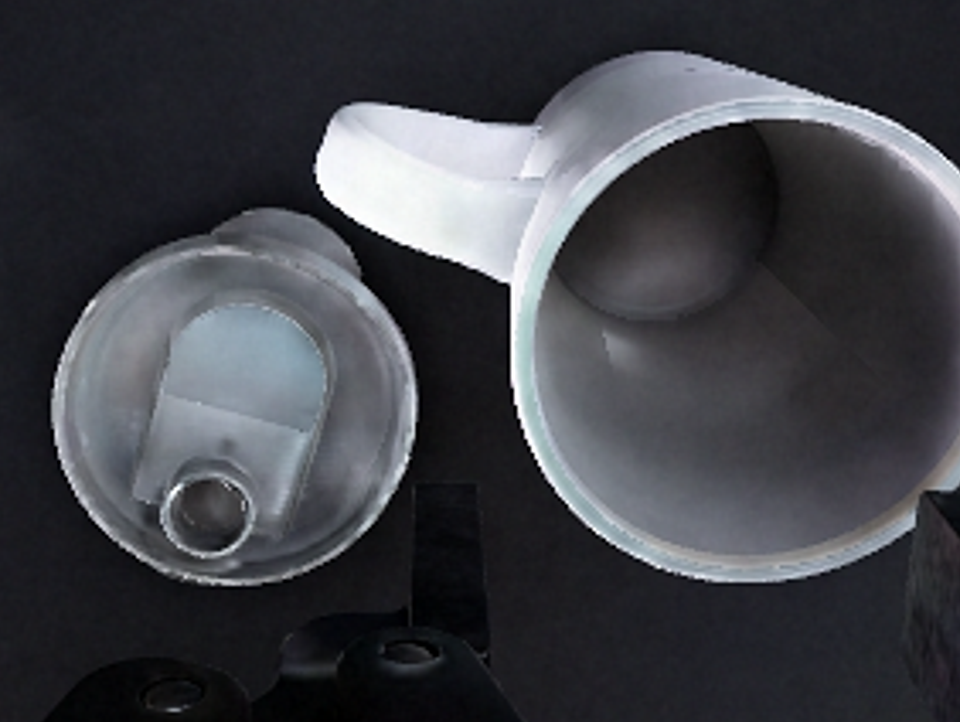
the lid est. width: 4 inches
